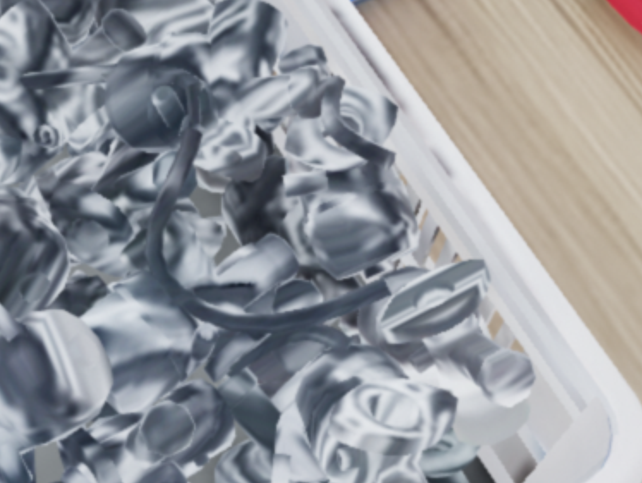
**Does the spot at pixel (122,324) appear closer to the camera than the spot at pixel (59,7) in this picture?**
Yes

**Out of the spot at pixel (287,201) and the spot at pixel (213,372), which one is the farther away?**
The spot at pixel (287,201)

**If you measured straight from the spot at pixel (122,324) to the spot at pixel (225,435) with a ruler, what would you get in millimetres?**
76 mm

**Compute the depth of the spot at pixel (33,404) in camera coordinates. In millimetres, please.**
480 mm

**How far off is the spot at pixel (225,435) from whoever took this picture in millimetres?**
566 mm

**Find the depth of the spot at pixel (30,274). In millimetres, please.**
554 mm

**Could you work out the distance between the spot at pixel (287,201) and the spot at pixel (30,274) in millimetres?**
135 mm

